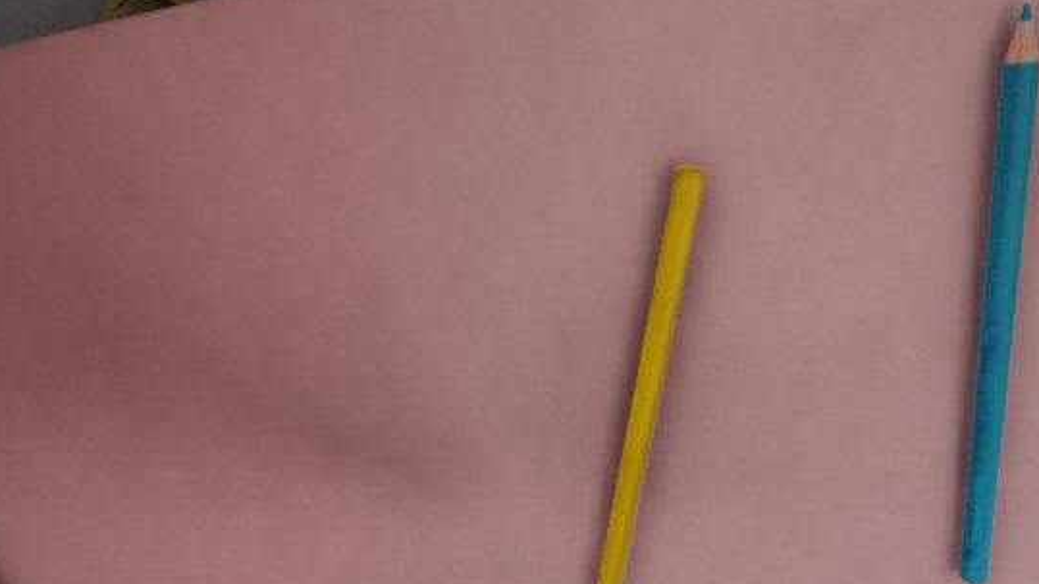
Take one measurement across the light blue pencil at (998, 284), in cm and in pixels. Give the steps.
Physical size ~ 16.3 cm
Edges: (969, 583), (1027, 4)
Apparent size = sqrt((1027 - 969)**2 + (583 - 4)**2) = 582 px
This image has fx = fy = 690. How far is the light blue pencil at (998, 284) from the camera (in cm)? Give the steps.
Distance = focal length * physical size / apparent size = 690 * 16.3 / 582 = 19.3 cm
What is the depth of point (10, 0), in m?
0.38
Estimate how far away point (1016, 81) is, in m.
0.17
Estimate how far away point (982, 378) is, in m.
0.19
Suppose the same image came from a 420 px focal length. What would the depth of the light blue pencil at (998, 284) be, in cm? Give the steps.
Distance = focal length * physical size / apparent size = 420 * 16.3 / 582 = 11.8 cm
